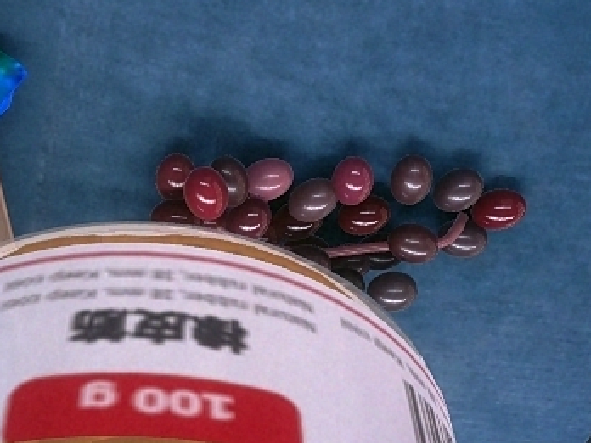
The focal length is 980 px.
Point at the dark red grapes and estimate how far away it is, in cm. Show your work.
Position in the image: (264, 180)
Opposite edges: (160, 203), (488, 237)
Apparent size = sqrt((488 - 160)^2 + (237 - 203)^2) = 330 px
Physical size: about 14.1 cm
Distance from the camera = focal length * physical size / apparent size = 980 * 14.1 / 330 = 41.9 cm
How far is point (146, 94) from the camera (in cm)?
38.9
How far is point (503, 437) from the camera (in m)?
0.52
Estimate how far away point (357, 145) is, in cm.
40.4
